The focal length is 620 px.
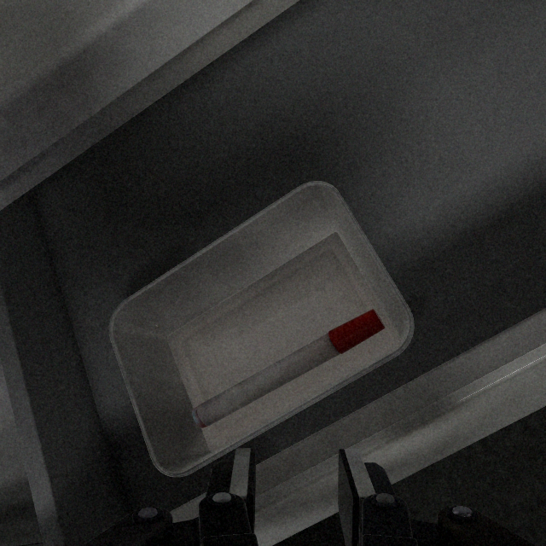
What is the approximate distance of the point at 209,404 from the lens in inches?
15.23

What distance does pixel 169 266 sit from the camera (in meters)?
0.451

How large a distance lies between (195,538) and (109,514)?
0.266 meters

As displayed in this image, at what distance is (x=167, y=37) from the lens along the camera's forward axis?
28.6 centimetres

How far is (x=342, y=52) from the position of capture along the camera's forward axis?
1.470ft

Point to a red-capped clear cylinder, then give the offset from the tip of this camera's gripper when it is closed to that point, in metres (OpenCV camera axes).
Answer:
[347, 340], offset (0.036, -0.027, 0.161)

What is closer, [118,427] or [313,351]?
[313,351]

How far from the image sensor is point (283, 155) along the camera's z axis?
44.1 cm

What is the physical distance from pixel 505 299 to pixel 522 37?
17.3cm

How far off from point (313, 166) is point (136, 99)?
0.138 metres

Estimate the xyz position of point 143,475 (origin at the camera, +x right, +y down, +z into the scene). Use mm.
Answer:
(-85, 133, 410)

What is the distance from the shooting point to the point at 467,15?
41.8 cm

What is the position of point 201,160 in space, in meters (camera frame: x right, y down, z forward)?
(-0.054, -0.084, 0.468)

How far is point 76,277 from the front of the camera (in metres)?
0.481

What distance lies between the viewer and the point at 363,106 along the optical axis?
42.8 centimetres

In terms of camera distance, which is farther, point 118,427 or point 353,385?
point 118,427

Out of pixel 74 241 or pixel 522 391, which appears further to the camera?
pixel 74 241

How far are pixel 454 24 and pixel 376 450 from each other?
30.9 centimetres
